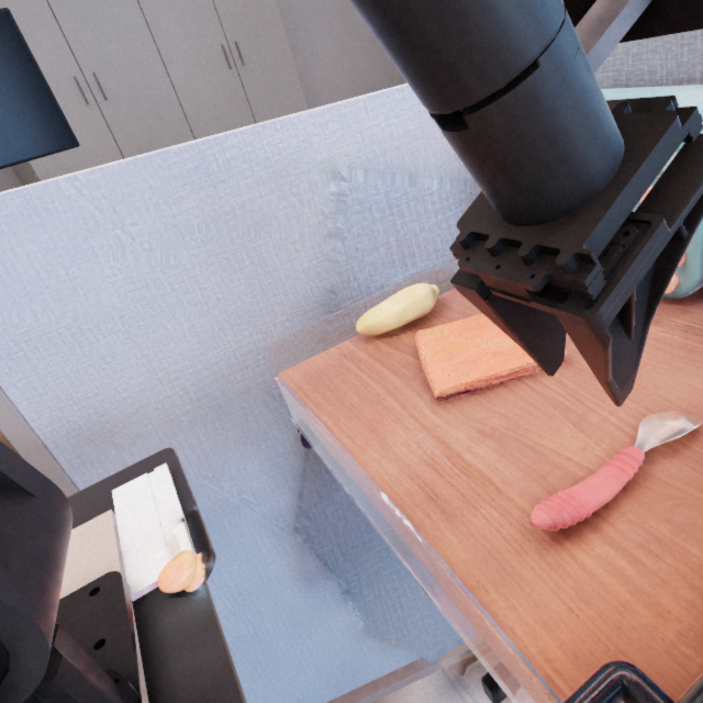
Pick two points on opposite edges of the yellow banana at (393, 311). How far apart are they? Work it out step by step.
Physical span ≈ 9.5 cm
Edges: (355, 329), (439, 290)
Span in pixels = √((439 - 355)² + (329 - 290)²) = 93 px
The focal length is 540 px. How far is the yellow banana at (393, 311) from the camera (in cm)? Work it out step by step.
Distance = focal length · physical span / span in pixels = 540 · 9.5 / 93 = 55.2 cm
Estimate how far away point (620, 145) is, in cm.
20.6
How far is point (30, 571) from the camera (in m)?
0.177
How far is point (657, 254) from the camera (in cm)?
20.5
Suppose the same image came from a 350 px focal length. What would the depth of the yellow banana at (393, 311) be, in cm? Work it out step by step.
Distance = focal length · physical span / span in pixels = 350 · 9.5 / 93 = 35.8 cm
